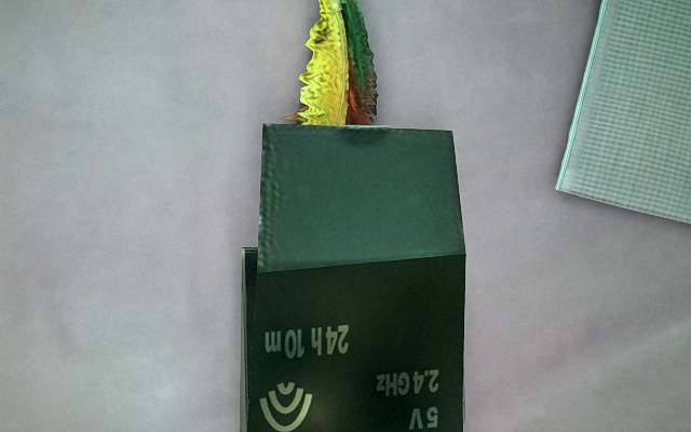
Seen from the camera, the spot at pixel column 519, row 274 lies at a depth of 1.32 m.
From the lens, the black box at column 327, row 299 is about 1.20 m away.
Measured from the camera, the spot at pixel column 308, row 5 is 1.33 m away.
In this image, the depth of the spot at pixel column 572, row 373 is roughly 1.32 m.
